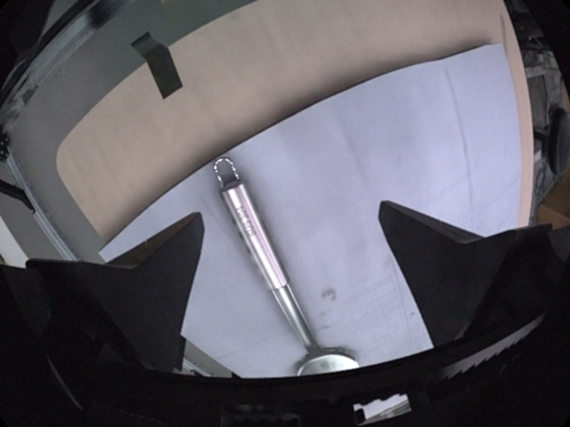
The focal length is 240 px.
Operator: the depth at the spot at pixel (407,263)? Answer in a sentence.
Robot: The camera is 0.091 m from the spot at pixel (407,263).
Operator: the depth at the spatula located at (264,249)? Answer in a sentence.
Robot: The camera is 0.187 m from the spatula located at (264,249).
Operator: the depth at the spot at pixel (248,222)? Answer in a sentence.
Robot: The camera is 0.176 m from the spot at pixel (248,222).
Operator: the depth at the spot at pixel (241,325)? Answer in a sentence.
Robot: The camera is 0.241 m from the spot at pixel (241,325).
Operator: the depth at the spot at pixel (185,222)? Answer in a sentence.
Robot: The camera is 0.094 m from the spot at pixel (185,222).
